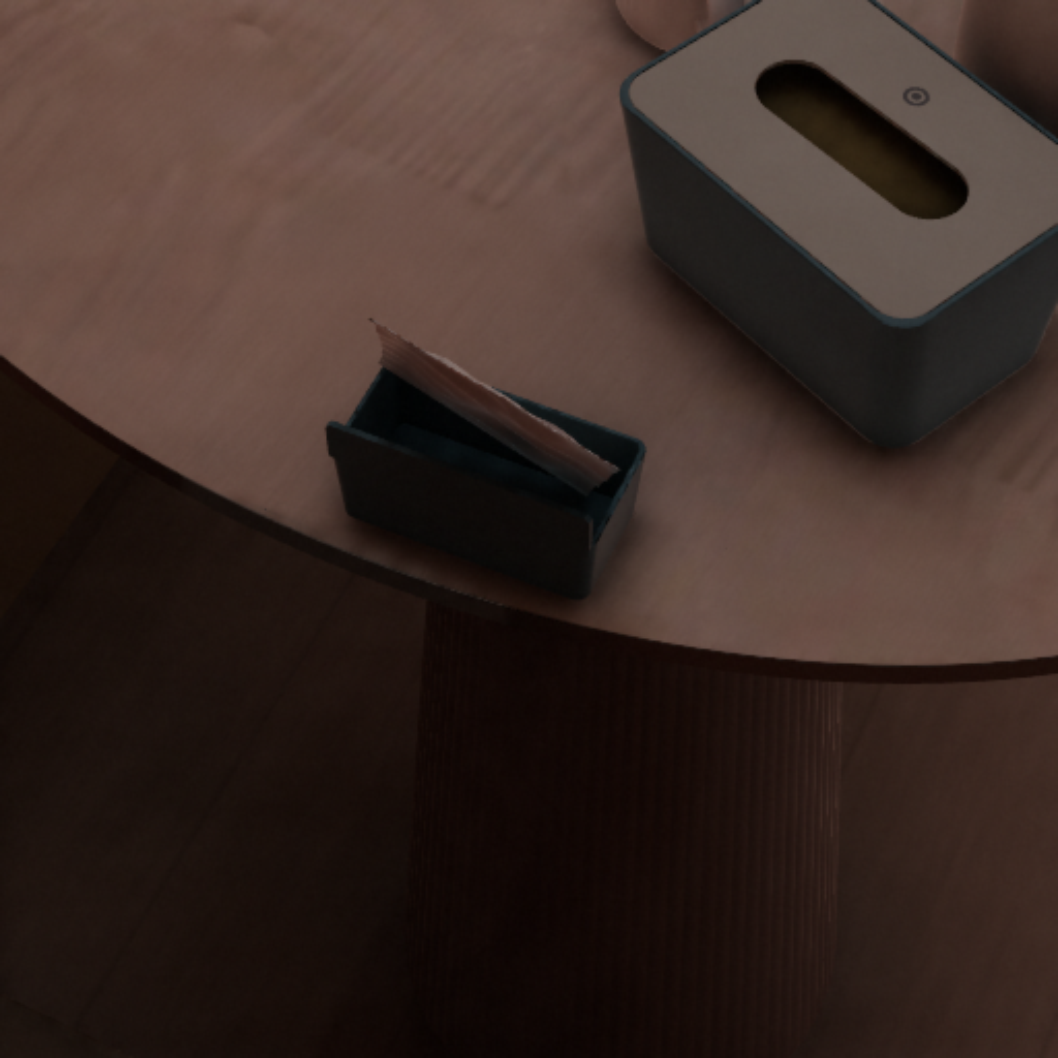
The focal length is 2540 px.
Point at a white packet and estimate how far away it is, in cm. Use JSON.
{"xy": [463, 387], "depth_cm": 87.8}
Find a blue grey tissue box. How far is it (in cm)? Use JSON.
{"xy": [713, 230], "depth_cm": 99.1}
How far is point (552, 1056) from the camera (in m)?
1.575
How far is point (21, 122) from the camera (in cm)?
111.0
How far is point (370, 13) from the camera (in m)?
1.148
